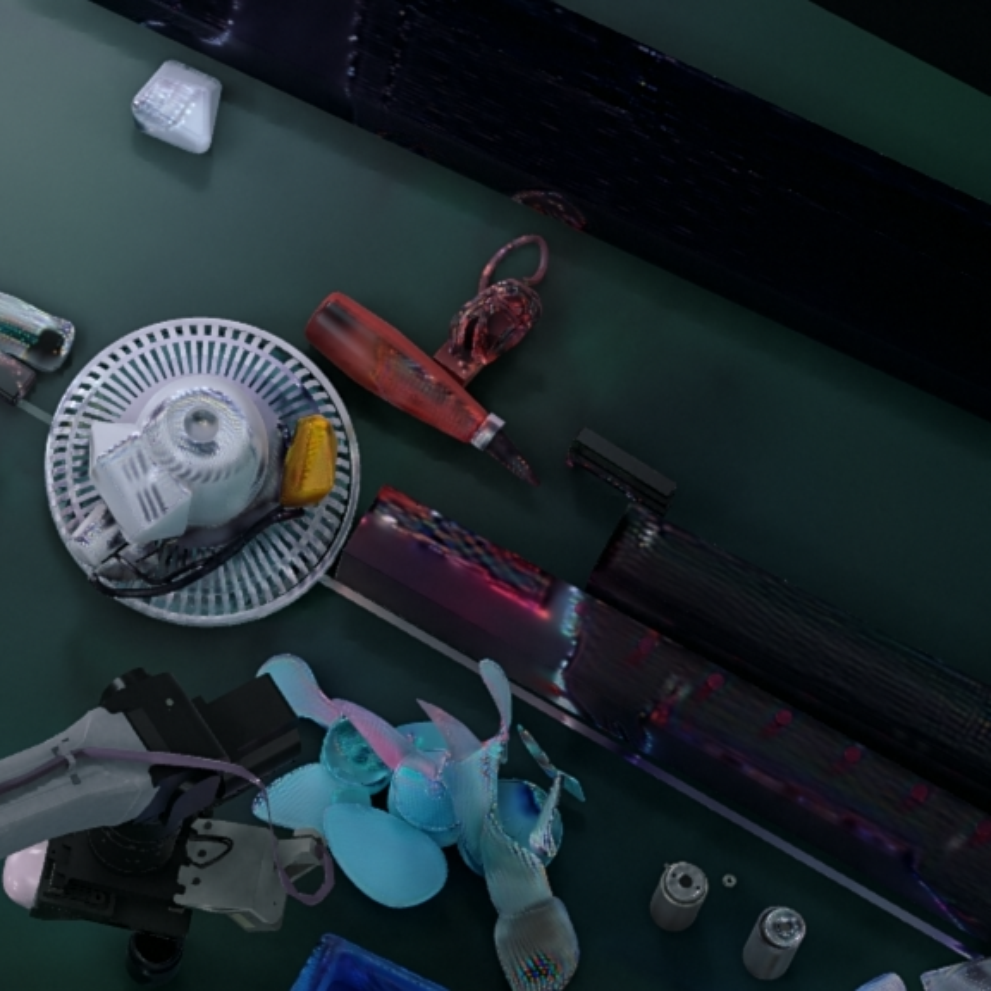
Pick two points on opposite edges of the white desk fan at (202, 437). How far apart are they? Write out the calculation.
Physical span: about 21.3 cm
Edges: (202, 318), (202, 625)
Span in the image = 625 - 318 = 307 px
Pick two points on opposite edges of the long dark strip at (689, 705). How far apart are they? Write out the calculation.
Physical span: about 7.8 cm
Edges: (659, 760), (713, 662)
Span in the image = sqrt((713 - 659)^2 + (760 - 662)^2) = 112 px
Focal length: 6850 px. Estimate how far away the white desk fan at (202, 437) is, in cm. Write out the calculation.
Depth = focal length * physical span / span in the image = 6850 * 21.3 / 307 = 475.3 cm
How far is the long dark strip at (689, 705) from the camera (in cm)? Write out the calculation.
Depth = focal length * physical span / span in the image = 6850 * 7.8 / 112 = 477.1 cm
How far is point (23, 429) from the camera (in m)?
4.737
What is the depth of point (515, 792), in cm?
462.8
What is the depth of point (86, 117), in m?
4.840
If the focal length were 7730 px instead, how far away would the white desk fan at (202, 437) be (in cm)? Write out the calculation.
Depth = focal length * physical span / span in the image = 7730 * 21.3 / 307 = 536.3 cm
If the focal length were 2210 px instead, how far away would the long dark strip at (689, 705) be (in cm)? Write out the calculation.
Depth = focal length * physical span / span in the image = 2210 * 7.8 / 112 = 153.9 cm
